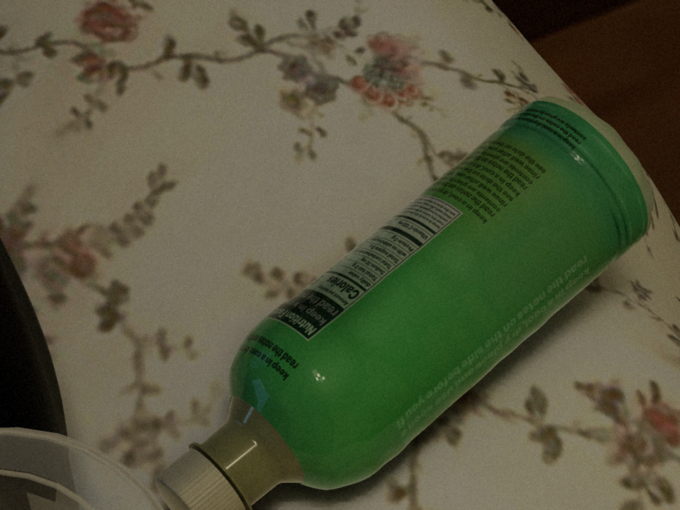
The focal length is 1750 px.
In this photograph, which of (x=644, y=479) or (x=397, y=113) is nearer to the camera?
(x=644, y=479)

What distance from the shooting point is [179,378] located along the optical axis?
65.1 cm

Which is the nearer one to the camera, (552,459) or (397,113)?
(552,459)

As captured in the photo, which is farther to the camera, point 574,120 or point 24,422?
point 574,120

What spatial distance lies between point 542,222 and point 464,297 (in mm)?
41

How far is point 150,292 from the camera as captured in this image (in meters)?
0.669

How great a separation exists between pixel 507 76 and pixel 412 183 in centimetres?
8.1

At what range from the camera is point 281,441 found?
0.588 meters

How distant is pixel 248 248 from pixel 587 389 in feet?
0.459

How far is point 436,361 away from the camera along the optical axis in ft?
1.959

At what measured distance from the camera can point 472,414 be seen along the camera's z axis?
0.641 metres

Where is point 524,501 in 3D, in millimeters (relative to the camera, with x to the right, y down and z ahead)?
(66, 87, 622)

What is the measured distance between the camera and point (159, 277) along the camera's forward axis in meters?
0.672

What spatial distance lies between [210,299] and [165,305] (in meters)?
0.018

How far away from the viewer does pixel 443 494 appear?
62.2 centimetres

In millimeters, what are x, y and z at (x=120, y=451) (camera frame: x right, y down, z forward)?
(-80, 71, 639)

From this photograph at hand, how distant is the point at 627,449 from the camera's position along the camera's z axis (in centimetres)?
63.9
